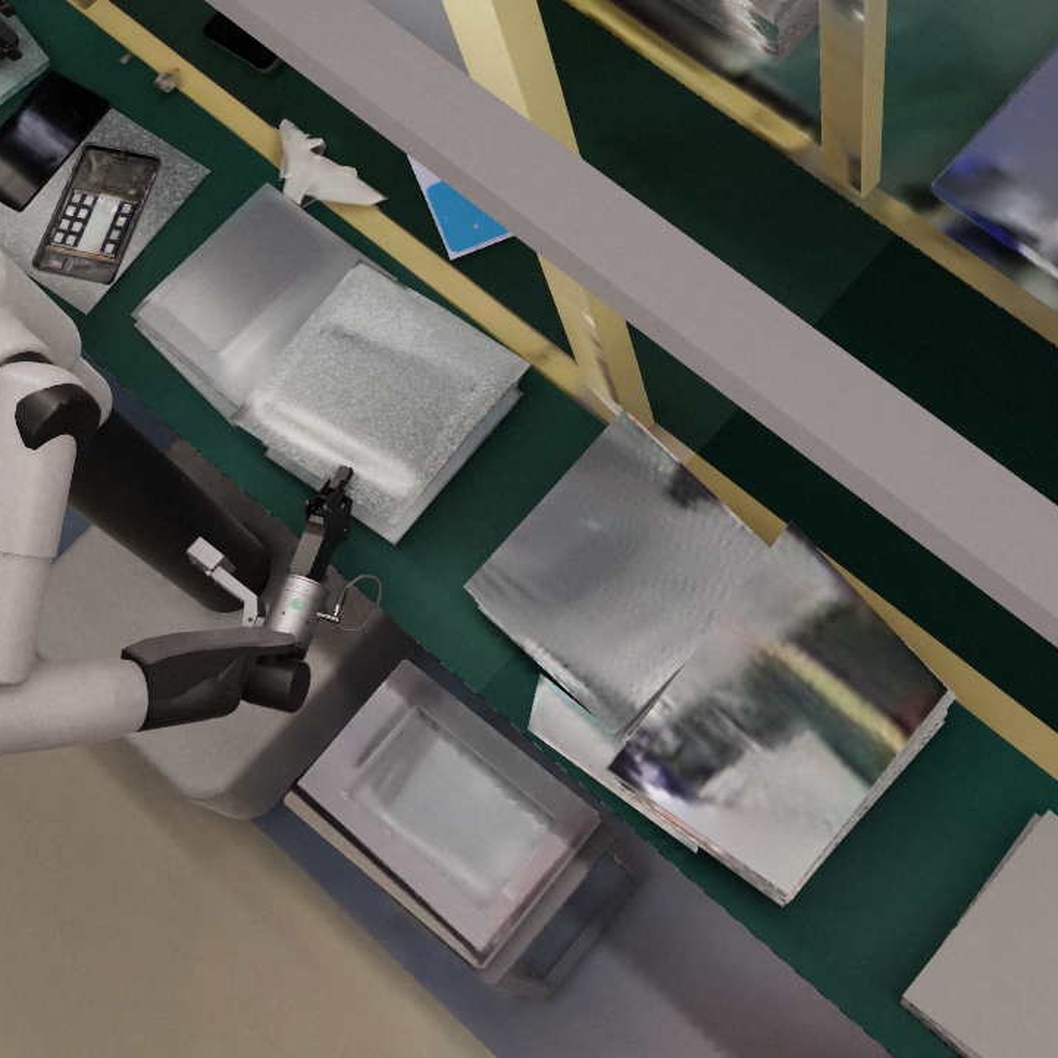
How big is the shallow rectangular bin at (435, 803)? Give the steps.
True span ≈ 36.4 cm
Edge pixels: (345, 726), (542, 894)
Span in pixels = √((542 − 345)² + (894 − 726)²) = 259 px
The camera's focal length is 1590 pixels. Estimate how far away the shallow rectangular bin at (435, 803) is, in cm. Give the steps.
Distance = focal length × true span ÷ span in pixels = 1590 × 36.4 ÷ 259 = 223.5 cm
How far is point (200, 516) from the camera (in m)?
2.193
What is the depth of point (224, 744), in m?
2.374
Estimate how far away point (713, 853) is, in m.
1.752
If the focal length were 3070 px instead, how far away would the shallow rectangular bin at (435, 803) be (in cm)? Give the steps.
Distance = focal length × true span ÷ span in pixels = 3070 × 36.4 ÷ 259 = 431.5 cm
